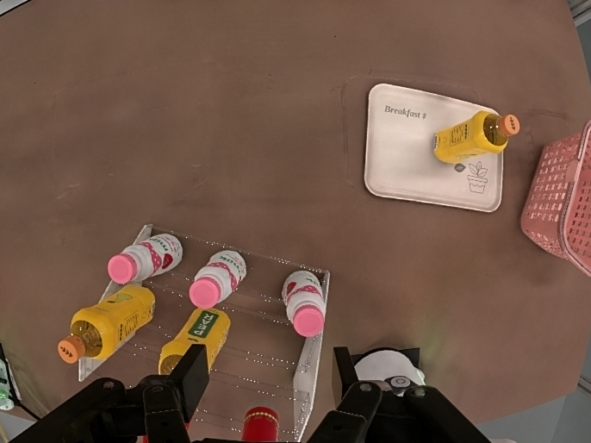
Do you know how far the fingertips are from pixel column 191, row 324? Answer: 12.3 in
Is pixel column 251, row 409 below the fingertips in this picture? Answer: yes
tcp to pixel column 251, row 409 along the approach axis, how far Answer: 9.5 in
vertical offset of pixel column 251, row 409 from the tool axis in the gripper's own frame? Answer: down by 8.1 in
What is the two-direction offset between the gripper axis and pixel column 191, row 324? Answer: left by 5.1 in; down by 3.5 in
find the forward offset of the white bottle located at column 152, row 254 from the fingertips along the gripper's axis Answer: 12.3 in
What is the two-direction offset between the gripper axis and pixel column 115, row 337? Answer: left by 8.5 in; down by 3.5 in
